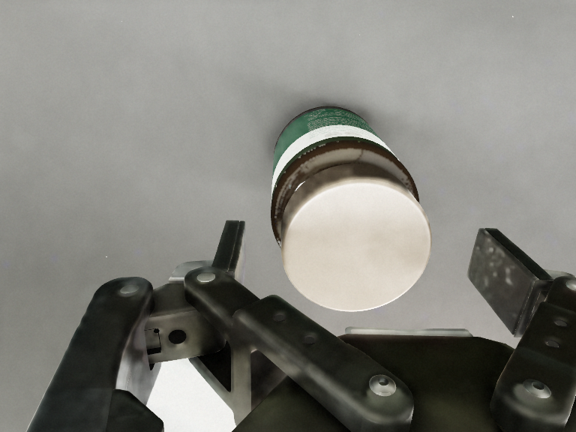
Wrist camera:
<question>Which is the far one, pixel (565, 184) or pixel (546, 301)?</question>
<answer>That would be pixel (565, 184).</answer>
<question>what depth is pixel (67, 382) at
(in centimeters)</question>
<answer>7.7 cm or so.</answer>
<question>If you stretched a string from pixel (546, 301) straight to pixel (208, 214), how long would it be? (in centimeters)</question>
<answer>About 20.3 cm.</answer>
<question>What's the camera's distance to pixel (553, 129)? (in centimeters)</question>
<answer>Looks like 25.3 cm.</answer>
<question>I'm checking: pixel (202, 82) further than 50 cm from the camera?</question>
<answer>no</answer>
<question>How far does pixel (565, 184) sit from pixel (553, 129)? (in centimeters)</question>
<answer>Straight line: 3.9 cm.</answer>
<question>Please tell me the depth of pixel (208, 214) as seen from the camera. (in centimeters)</question>
<answer>The camera is 27.2 cm from pixel (208, 214).</answer>
<question>What is the Euclidean distance between pixel (67, 382) and pixel (202, 82)? (in centimeters)</question>
<answer>It's about 19.3 cm.</answer>
